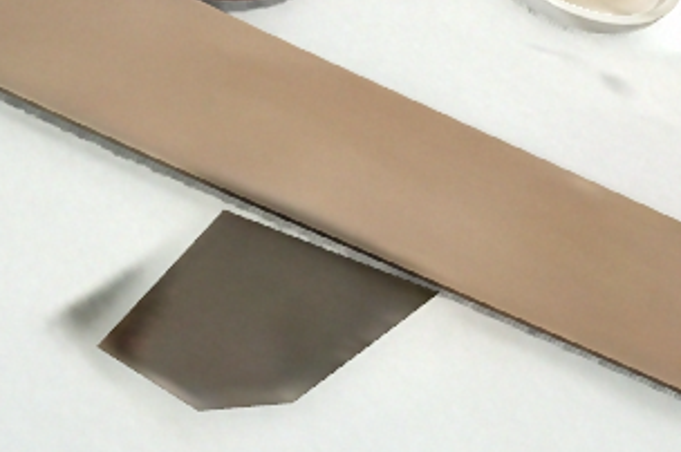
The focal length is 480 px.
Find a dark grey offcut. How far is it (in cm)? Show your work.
Pixel: (182, 334)
Edges: (189, 246), (328, 375)
Apparent size = sqrt((328 - 189)^2 + (375 - 246)^2) = 190 px
Actual size ≈ 6.1 cm
Depth = focal length * actual size / apparent size = 480 * 6.1 / 190 = 15.4 cm
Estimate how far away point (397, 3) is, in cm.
22.0
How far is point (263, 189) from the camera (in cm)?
16.0
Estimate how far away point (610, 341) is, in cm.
16.1
